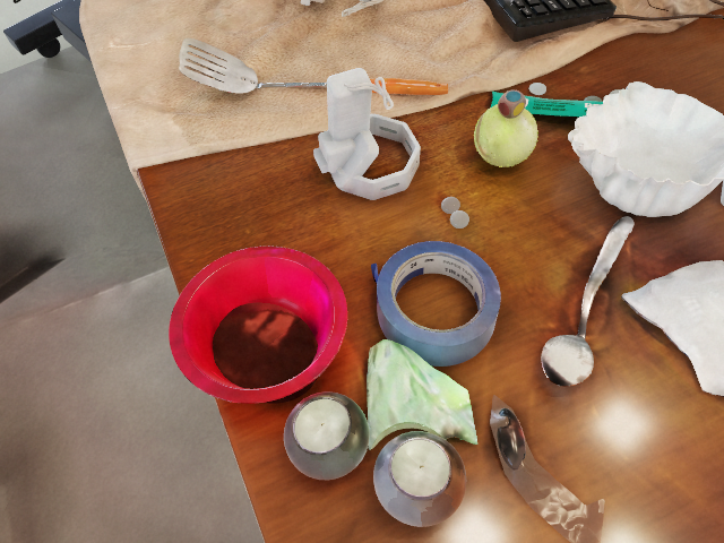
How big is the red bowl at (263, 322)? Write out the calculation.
Real span ~ 14.7 cm
Endpoints: (169, 325), (347, 325)
Span in pixels = 347 - 169 = 178 px
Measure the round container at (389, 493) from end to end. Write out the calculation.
Real span ~ 6.6 cm
Endpoints: (385, 444), (453, 512)
Span in pixels = sqrt((453 - 385)**2 + (512 - 444)**2) = 96 px
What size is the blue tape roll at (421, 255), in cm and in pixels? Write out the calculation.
Real span ~ 11.7 cm
Endpoints: (430, 241), (447, 366)
Span in pixels = sqrt((447 - 430)**2 + (366 - 241)**2) = 126 px
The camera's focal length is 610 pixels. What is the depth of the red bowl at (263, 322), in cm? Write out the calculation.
Depth = focal length * real span / span in pixels = 610 * 14.7 / 178 = 50.4 cm
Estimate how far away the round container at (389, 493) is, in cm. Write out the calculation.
Depth = focal length * real span / span in pixels = 610 * 6.6 / 96 = 41.9 cm
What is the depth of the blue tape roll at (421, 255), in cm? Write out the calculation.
Depth = focal length * real span / span in pixels = 610 * 11.7 / 126 = 56.6 cm
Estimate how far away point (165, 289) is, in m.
1.50
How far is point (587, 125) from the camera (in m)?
0.63
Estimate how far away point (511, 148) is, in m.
0.60
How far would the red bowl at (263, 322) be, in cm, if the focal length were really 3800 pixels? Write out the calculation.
Depth = focal length * real span / span in pixels = 3800 * 14.7 / 178 = 313.8 cm
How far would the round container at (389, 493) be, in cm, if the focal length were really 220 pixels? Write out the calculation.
Depth = focal length * real span / span in pixels = 220 * 6.6 / 96 = 15.1 cm
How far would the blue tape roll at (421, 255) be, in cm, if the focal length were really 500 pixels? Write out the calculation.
Depth = focal length * real span / span in pixels = 500 * 11.7 / 126 = 46.4 cm
